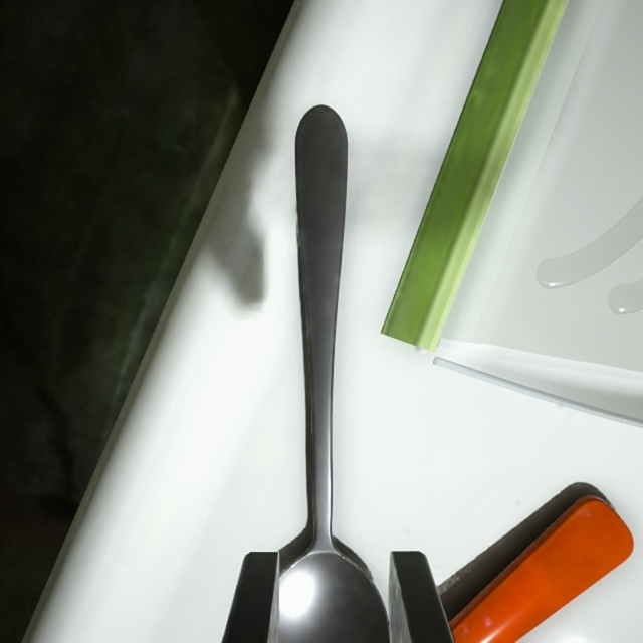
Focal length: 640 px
The gripper should point straight at point (226,294). How far must it move in each in-plane direction? Report lengths in cm. Answer in JSON. Count right and up as positive.
Answer:
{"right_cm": -2.9, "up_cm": 5.1}
The orange spoon located at (560,576), relative to the gripper: left side or right side? Answer in JSON.
Answer:
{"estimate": "right"}
what in-plane offset gets the end effector aligned with the grey spoon located at (345,602) in the wrist cam view
Report lengths in cm. Answer in JSON. Use signs: + is right and up.
Answer:
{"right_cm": 0.4, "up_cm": -4.0}
Looking at this frame, how far are the fingertips from point (287,20)? Report lengths in cm. Answer in JSON.
Answer:
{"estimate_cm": 15.0}
